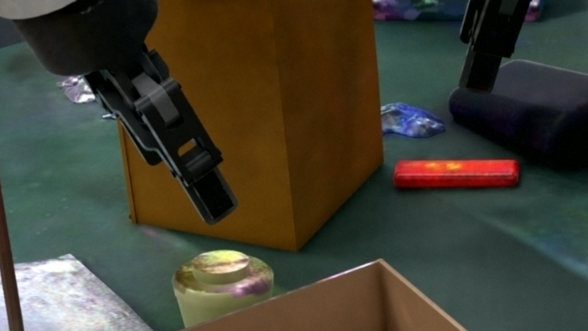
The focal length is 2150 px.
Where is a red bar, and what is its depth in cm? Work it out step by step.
Location: (448, 175)
Edges: (394, 174), (518, 173)
Span in pixels = √((518 − 394)² + (174 − 173)²) = 124 px
Real span ≈ 8.2 cm
Depth = focal length × real span / span in pixels = 2150 × 8.2 / 124 = 142.2 cm
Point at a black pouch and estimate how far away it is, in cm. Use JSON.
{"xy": [571, 125], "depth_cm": 141.2}
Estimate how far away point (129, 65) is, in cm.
116.6
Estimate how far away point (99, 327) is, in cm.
128.0
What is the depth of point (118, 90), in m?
1.190
